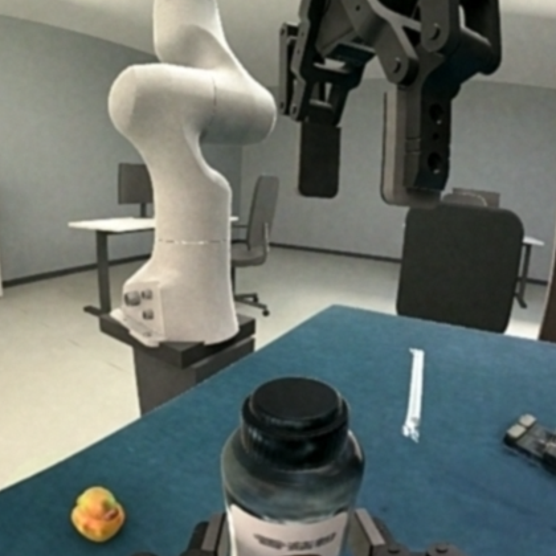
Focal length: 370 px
jaws-to-wrapped plastic straw at pixel x=417, y=377 translation ... Right: 18.1 centimeters, up: 3.4 centimeters, forward: 27.5 centimeters.
the small yellow toy duck at pixel x=98, y=506 left/right of gripper ... Left.
left/right shift for the long dark bar at pixel x=543, y=452 ... Right: 25.9 centimeters.
